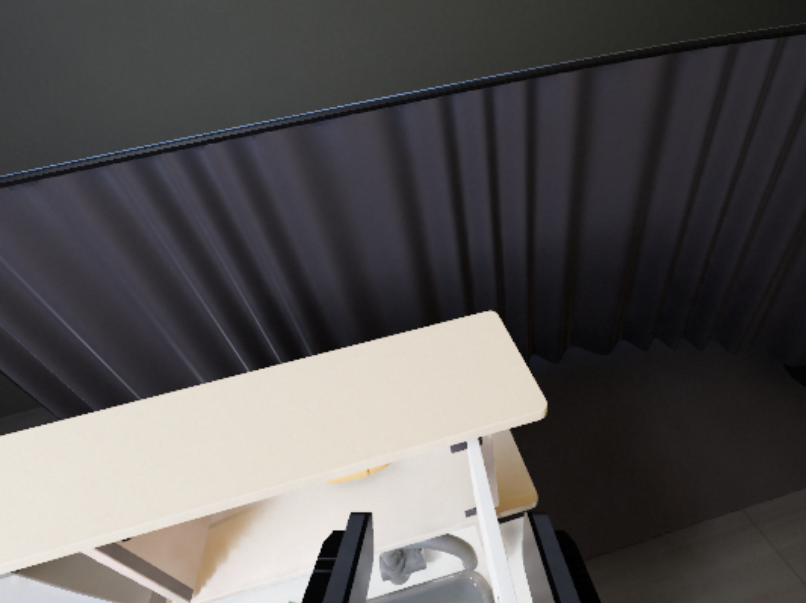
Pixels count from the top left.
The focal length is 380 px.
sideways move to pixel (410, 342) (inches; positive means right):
-1
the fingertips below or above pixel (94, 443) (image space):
below
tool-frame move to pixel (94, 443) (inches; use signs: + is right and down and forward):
[-11, 3, 7]
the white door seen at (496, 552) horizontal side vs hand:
right
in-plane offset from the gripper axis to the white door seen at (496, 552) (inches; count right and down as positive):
[1, 3]
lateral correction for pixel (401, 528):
left
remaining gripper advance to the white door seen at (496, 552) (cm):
7
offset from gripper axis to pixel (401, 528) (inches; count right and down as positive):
[-1, 7]
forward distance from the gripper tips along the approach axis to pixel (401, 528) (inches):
8
